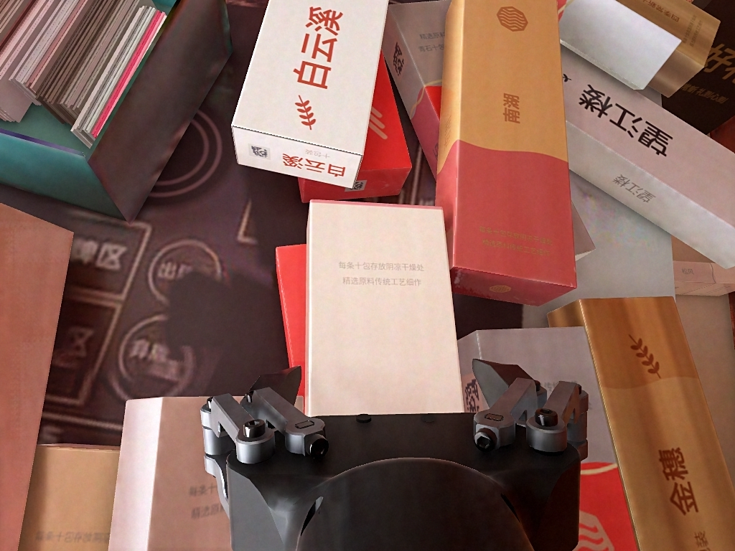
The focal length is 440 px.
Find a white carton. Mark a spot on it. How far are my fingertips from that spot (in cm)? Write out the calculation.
Where the fingertips would meet: pixel (386, 364), depth ≈ 23.2 cm
White carton: pixel (309, 47), depth ≈ 32.3 cm
Ahead = object depth - fingertip depth = 32.3 - 23.2 = 9.1 cm
Right of the fingertips ≈ -5.3 cm
Down from the fingertips ≈ -21.5 cm
Distance = √(ahead² + right² + down²) = √(9.1² + (-5.3)² + (-21.5)²) = 23.9 cm
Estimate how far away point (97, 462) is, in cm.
25.3
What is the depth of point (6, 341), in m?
0.249
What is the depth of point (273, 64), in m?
0.312
